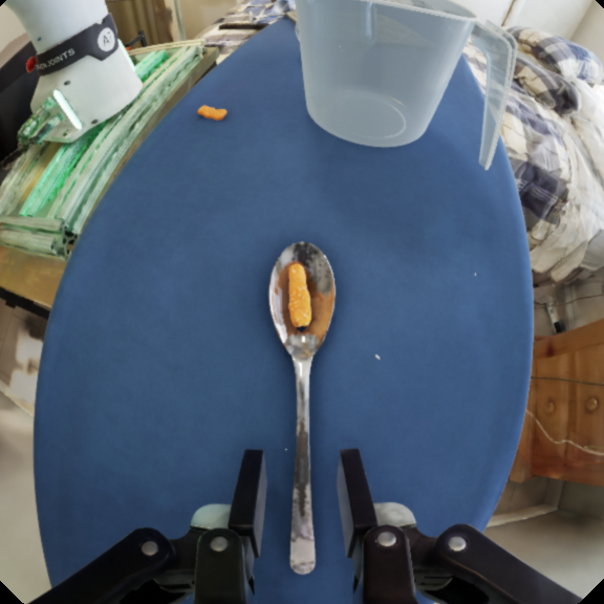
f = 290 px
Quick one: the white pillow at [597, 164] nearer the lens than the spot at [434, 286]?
No.

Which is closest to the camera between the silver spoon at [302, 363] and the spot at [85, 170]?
silver spoon at [302, 363]

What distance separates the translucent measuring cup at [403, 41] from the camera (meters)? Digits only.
0.098

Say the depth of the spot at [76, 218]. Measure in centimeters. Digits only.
26.4

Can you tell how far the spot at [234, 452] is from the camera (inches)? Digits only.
4.9

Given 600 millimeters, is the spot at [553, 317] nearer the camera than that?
No.

